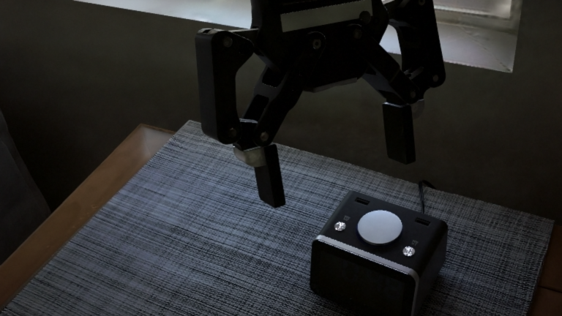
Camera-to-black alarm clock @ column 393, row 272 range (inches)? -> 21.0
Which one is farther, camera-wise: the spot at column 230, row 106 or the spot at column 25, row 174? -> spot at column 25, row 174
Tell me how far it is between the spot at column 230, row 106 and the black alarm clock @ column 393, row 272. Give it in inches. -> 10.2
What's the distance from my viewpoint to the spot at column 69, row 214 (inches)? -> 28.5
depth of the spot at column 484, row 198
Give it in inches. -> 30.1
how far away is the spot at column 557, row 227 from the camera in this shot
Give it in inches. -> 24.9
